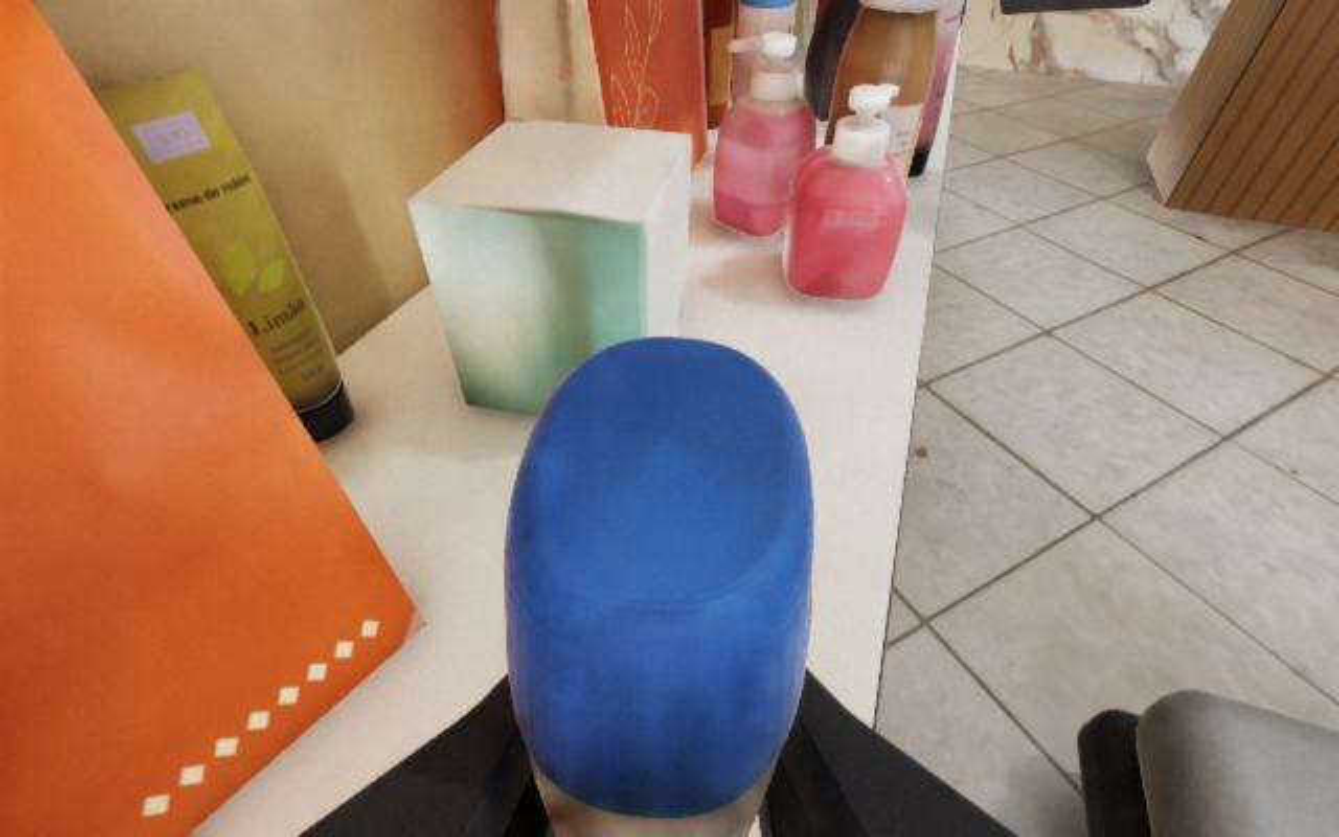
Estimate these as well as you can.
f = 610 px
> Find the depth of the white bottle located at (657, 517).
5.6 cm.
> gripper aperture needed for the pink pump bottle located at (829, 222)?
6.3 cm.
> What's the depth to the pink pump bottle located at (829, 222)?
33.2 cm.
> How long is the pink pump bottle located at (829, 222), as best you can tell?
9.2 cm.
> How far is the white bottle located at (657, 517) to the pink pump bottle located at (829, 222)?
31.1 cm.
